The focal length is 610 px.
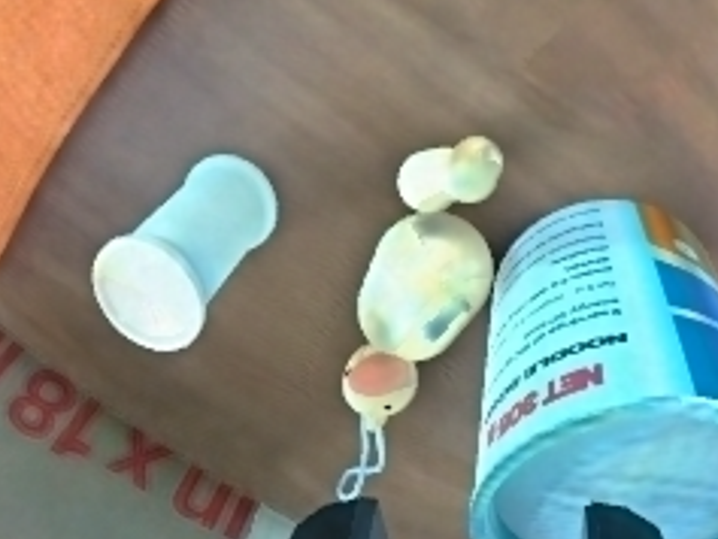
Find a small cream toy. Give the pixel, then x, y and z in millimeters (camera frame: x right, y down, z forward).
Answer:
[431,264], at (17, -1, 140)

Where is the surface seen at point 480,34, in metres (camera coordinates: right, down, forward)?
(0.026, -0.055, 0.135)

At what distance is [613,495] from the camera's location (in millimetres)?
107

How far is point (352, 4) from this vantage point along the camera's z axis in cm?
13.9

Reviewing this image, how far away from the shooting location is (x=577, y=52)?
0.131 meters

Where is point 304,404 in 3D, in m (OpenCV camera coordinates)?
(-0.020, 0.046, 0.210)

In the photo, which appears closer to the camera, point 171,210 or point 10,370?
point 171,210

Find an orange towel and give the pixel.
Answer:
(16, 25)

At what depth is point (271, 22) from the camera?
146 mm

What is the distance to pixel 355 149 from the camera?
6.22 inches

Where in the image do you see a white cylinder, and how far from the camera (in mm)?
[183,237], 135 mm

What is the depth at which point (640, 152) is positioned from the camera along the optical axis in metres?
0.139

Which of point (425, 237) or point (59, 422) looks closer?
point (425, 237)

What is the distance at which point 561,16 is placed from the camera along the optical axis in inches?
5.03

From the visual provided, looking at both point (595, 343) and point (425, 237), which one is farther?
point (425, 237)

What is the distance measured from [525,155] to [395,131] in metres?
0.033

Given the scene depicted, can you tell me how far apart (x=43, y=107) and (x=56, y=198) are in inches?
1.39

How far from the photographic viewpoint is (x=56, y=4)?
0.147 m

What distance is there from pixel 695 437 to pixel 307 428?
147 millimetres

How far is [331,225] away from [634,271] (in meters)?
0.085
